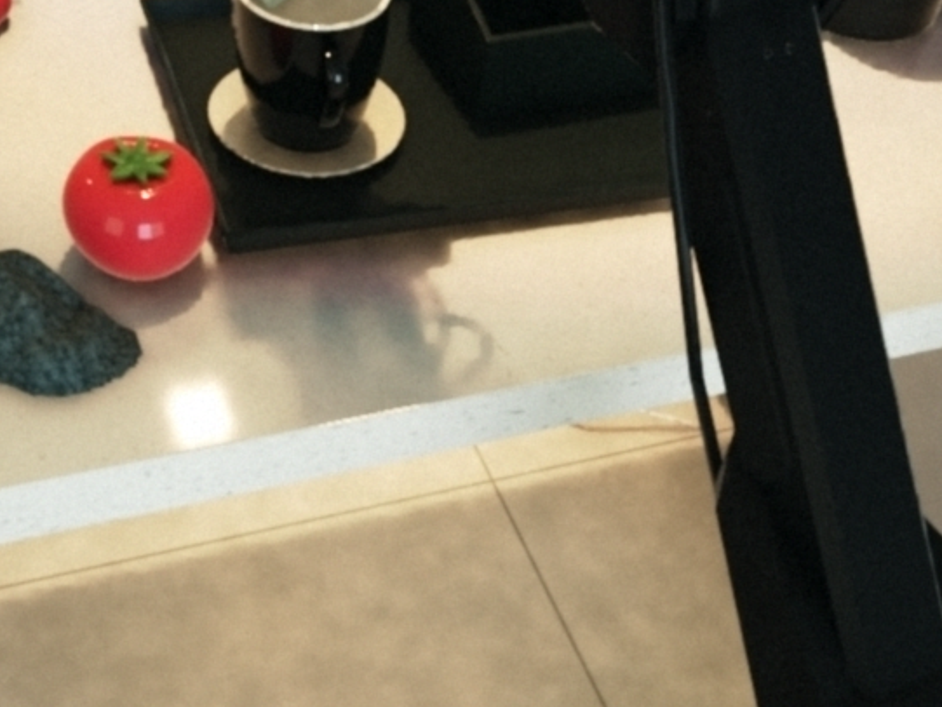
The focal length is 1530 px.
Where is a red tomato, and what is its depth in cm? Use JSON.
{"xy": [147, 180], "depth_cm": 80.3}
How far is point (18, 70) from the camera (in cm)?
94.7
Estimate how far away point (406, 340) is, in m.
0.84
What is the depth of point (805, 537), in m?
0.57
